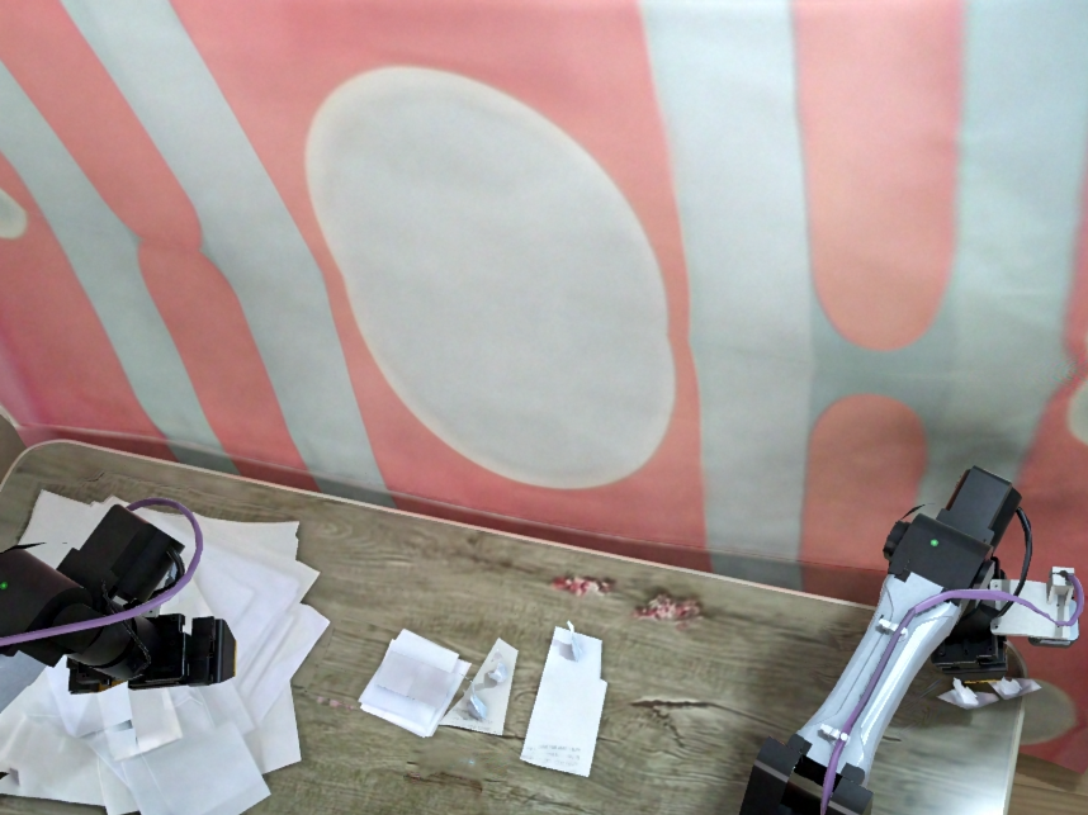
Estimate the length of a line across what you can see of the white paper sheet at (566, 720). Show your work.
Real size ≈ 14.8 cm
Edge pixels: (553, 769), (589, 636)
Size in pixels = √((589 - 553)² + (769 - 636)²) = 138 px
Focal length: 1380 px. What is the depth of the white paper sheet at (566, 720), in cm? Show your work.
Depth = focal length · real size / size in pixels = 1380 · 14.8 / 138 = 148.0 cm
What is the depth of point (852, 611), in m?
1.49
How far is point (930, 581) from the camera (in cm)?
112.0
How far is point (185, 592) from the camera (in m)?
1.55
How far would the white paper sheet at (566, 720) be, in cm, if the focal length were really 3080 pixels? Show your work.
Depth = focal length · real size / size in pixels = 3080 · 14.8 / 138 = 330.3 cm
